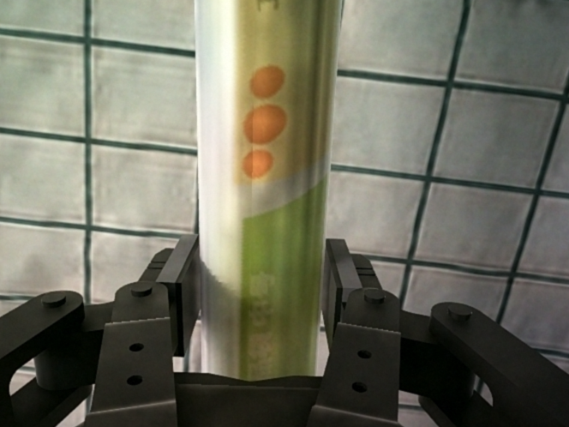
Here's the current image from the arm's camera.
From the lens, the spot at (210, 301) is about 134 mm away.
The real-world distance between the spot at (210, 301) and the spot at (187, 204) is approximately 79 mm.
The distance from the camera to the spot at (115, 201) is 204 mm.
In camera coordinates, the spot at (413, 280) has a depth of 217 mm.
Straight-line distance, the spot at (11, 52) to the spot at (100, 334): 136 mm.
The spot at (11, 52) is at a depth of 184 mm.
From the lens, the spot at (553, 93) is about 192 mm away.
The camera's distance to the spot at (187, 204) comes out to 205 mm.
